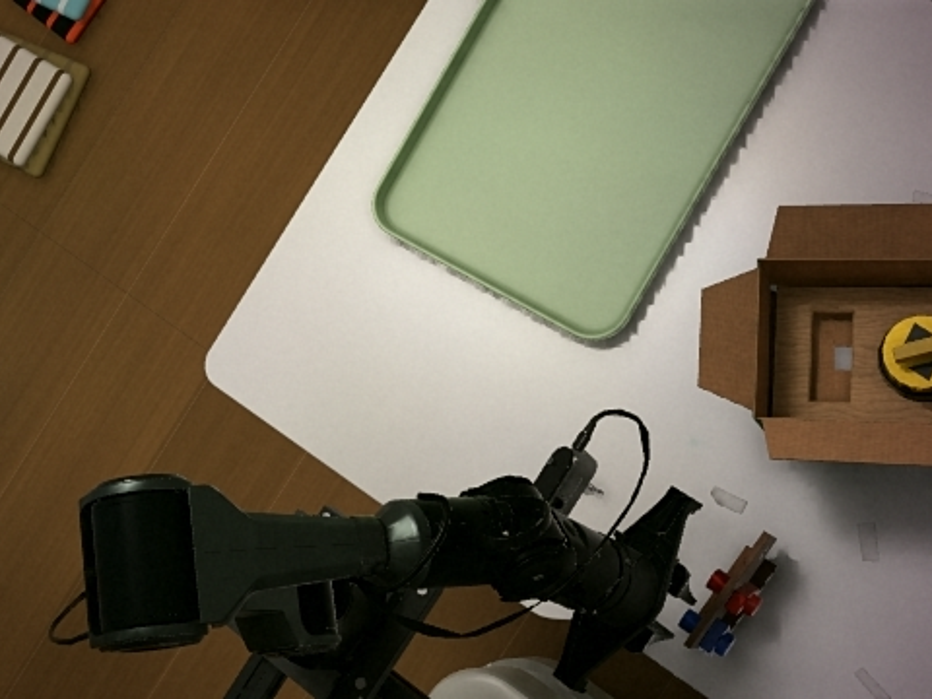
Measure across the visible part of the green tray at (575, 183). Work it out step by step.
Real size ~ 26.1 cm
Edge pixels: (462, 38), (710, 179)
Size in the image = sqrt((710 - 462)**2 + (179 - 38)**2) = 285 px
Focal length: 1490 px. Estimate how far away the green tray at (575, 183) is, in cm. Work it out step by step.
Depth = focal length * real size / size in the image = 1490 * 26.1 / 285 = 136.5 cm
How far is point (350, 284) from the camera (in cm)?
136.6
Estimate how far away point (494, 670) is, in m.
1.674
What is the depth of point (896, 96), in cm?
121.1
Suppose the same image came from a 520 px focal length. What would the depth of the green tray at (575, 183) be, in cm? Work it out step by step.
Depth = focal length * real size / size in the image = 520 * 26.1 / 285 = 47.6 cm
